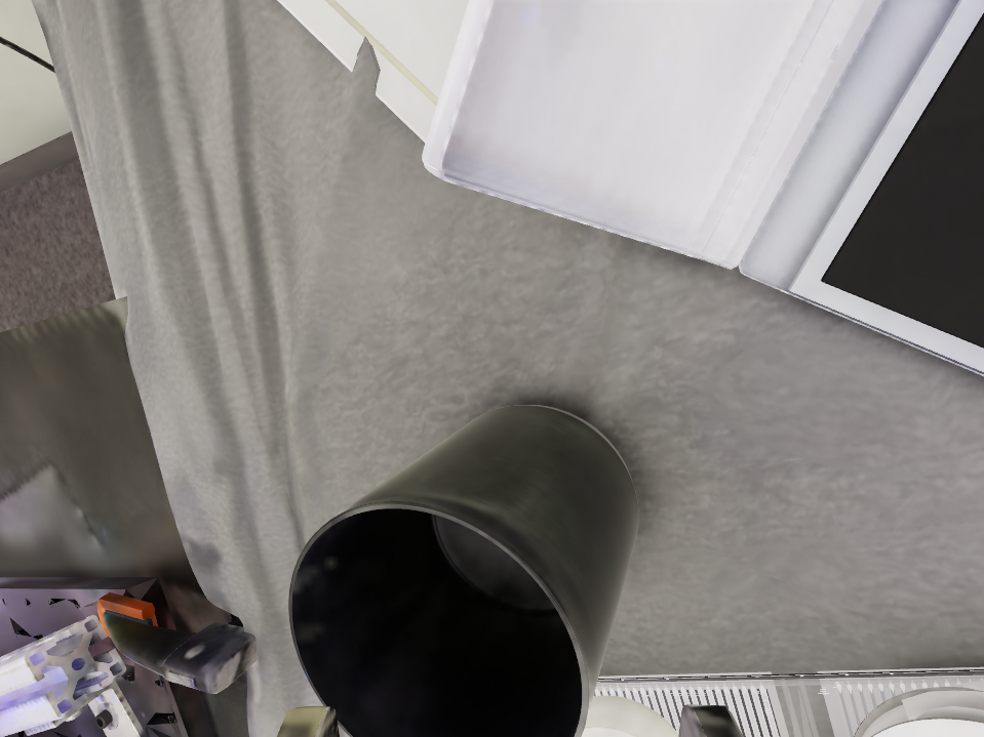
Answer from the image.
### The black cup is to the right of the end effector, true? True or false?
False

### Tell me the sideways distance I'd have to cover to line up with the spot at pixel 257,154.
Left by 103 mm

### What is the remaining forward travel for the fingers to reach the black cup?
119 mm

